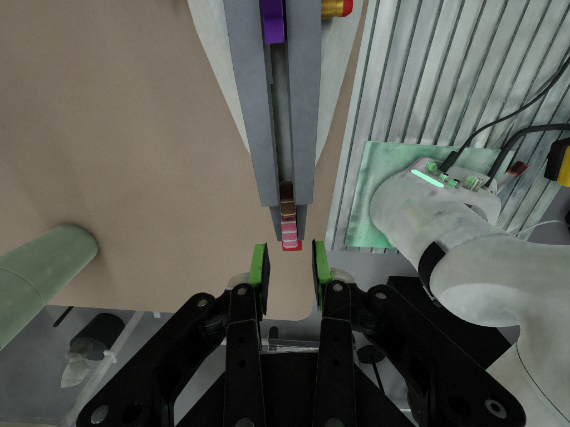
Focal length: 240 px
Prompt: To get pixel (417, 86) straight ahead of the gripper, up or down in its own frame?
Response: up

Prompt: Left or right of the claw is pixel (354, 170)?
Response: right

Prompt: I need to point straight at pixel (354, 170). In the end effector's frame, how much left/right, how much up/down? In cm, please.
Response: right 13; down 4

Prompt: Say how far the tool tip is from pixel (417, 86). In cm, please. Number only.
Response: 40

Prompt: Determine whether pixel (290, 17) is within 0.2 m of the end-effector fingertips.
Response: yes

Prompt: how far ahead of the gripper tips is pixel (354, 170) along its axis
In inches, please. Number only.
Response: 12

